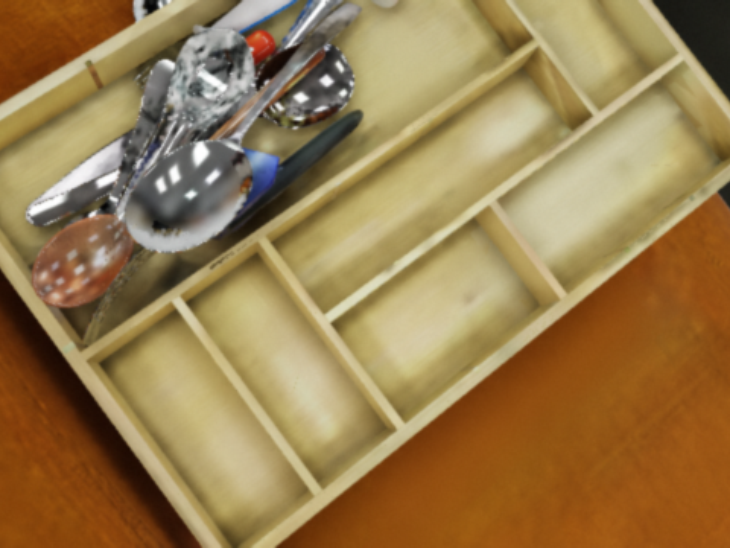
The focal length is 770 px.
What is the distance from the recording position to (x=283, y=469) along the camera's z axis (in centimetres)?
47.5

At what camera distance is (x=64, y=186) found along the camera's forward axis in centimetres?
48.0

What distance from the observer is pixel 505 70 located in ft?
1.674

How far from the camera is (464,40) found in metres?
0.538

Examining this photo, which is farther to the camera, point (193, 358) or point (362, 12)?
point (362, 12)

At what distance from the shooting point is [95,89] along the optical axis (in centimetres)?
49.2

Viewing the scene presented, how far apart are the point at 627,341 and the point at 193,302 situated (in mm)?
370

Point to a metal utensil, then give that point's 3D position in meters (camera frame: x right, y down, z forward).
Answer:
[198,194], at (-0.095, -0.046, 0.440)

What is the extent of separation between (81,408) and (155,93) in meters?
0.206

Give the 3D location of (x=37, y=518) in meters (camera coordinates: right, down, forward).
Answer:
(-0.167, 0.125, 0.394)

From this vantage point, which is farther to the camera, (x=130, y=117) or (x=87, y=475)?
(x=130, y=117)

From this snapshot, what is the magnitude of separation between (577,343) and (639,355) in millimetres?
57

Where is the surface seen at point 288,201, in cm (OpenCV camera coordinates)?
(-5.0, -4.7, 50.2)

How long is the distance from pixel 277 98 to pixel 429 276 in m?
0.151

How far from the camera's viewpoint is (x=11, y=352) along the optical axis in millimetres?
460

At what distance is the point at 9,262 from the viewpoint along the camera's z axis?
43.9cm

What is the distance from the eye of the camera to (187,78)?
0.485 m

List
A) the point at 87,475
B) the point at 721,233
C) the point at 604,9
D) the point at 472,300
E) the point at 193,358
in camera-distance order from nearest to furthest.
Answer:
the point at 87,475 < the point at 193,358 < the point at 472,300 < the point at 604,9 < the point at 721,233
